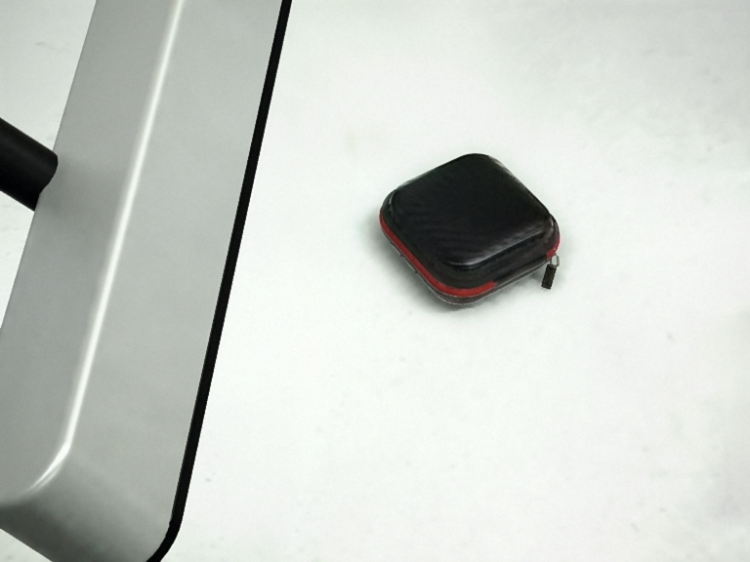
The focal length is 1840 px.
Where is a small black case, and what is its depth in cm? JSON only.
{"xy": [477, 242], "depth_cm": 87.2}
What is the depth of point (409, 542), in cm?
79.8
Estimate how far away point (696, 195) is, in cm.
94.6
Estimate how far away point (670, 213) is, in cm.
93.7
